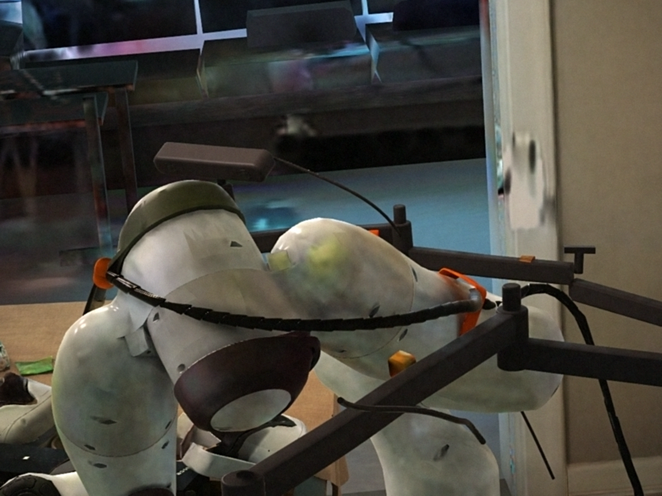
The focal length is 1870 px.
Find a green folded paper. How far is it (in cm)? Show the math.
Position in the image: (28, 367)
Opposite edges: (18, 369), (51, 363)
Size in the image = √((51 − 18)² + (369 − 363)²) = 34 px
Real size ≈ 5.5 cm
Distance = focal length × real size ÷ size in the image = 1870 × 5.5 ÷ 34 = 302.5 cm
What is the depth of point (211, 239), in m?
1.508
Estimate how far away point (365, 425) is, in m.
1.400
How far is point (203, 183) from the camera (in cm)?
154.7
